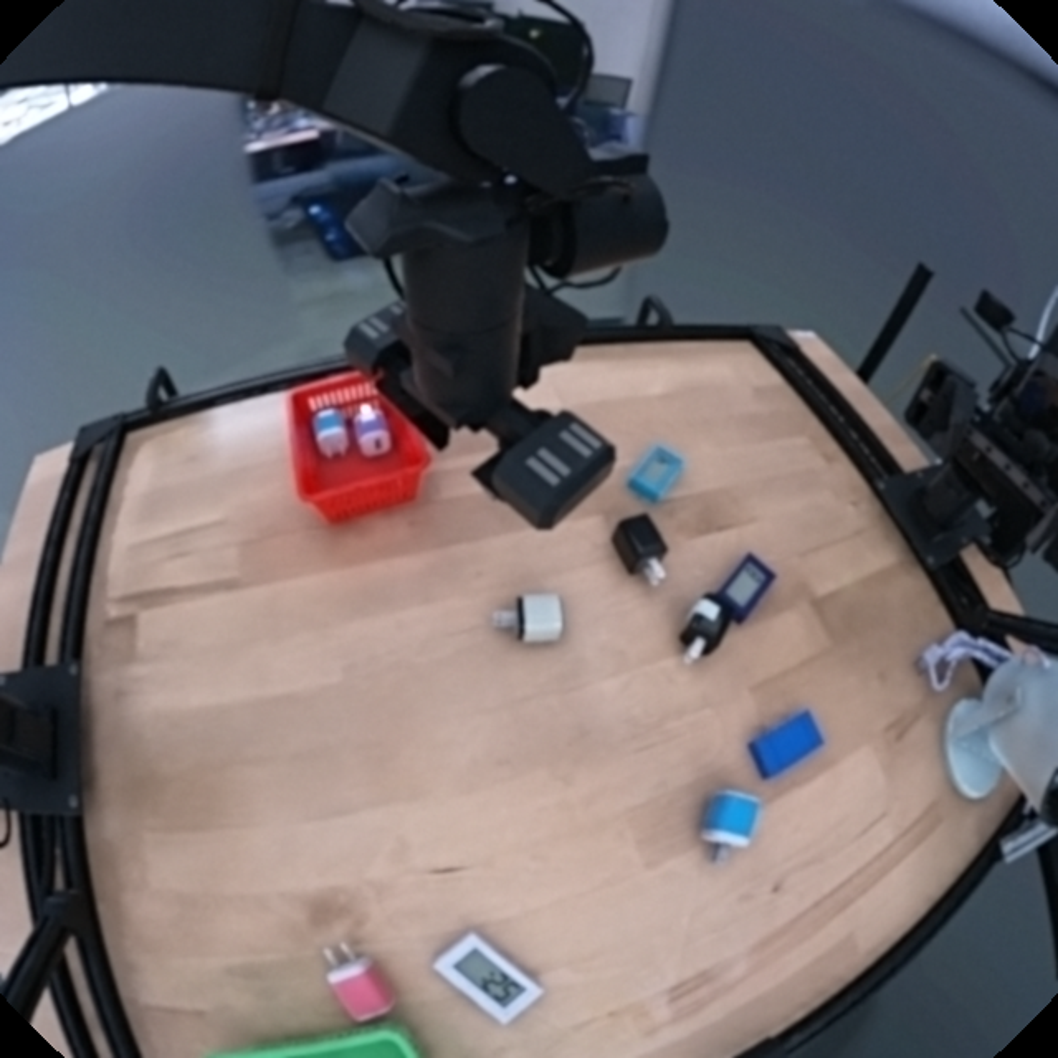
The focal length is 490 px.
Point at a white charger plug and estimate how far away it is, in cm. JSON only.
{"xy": [536, 610], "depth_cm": 33.7}
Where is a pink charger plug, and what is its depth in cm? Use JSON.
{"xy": [357, 979], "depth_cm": 18.5}
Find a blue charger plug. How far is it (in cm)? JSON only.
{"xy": [723, 812], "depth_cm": 26.4}
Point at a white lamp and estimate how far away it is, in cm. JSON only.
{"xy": [1009, 713], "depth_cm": 24.6}
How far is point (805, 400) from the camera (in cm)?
56.9
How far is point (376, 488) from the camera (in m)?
0.372
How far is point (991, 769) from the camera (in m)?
0.287
